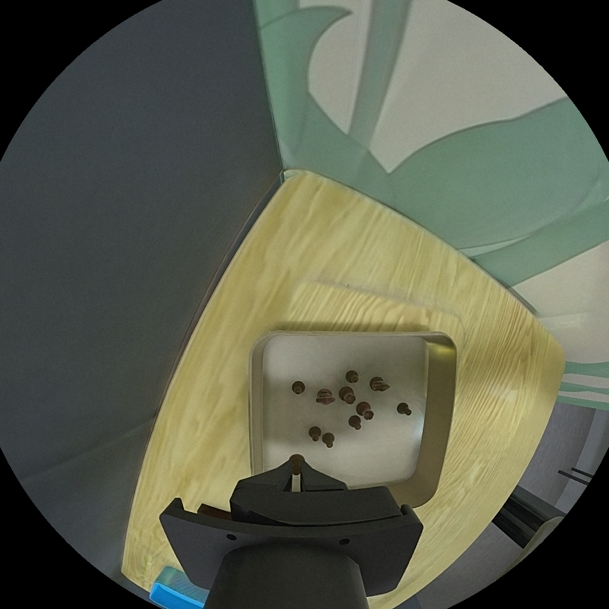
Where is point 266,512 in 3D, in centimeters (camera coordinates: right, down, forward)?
(-1.5, 8.4, 6.6)

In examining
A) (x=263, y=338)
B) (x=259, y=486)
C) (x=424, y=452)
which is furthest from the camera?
(x=424, y=452)

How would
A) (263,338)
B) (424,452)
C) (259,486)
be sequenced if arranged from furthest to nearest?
(424,452) → (263,338) → (259,486)

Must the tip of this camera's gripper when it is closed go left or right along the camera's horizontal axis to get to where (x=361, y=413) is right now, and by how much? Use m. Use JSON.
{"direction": "right", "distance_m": 0.063}

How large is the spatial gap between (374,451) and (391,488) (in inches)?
2.32

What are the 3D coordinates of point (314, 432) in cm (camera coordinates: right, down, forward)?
(1.0, 12.8, 20.7)

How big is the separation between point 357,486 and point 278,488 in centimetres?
18.8

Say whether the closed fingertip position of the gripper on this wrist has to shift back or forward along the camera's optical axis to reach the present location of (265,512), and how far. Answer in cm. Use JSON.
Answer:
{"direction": "back", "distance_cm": 8.2}

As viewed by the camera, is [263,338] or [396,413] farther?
[396,413]

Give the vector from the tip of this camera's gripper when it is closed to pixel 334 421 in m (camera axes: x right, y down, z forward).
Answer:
(0.037, -0.003, 0.070)

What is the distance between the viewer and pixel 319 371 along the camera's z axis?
8.81 inches

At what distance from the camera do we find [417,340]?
0.749 ft

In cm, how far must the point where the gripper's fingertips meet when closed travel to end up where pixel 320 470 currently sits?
8.8

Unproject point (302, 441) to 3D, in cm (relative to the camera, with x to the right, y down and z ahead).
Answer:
(-0.2, 14.3, 21.4)

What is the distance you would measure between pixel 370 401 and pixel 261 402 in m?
0.111

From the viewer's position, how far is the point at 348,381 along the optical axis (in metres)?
0.219

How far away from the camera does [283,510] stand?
67mm

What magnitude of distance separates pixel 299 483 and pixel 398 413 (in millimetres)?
136

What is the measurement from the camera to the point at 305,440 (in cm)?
21.4

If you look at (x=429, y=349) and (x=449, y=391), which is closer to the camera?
(x=449, y=391)

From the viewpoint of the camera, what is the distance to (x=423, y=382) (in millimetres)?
222

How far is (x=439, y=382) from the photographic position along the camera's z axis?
0.199 meters

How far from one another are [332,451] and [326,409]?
0.167 feet

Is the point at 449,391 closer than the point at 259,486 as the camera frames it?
No

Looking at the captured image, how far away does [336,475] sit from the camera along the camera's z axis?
20.8cm

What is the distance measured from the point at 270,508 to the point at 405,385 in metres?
0.196

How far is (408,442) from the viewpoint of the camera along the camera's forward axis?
0.698 feet
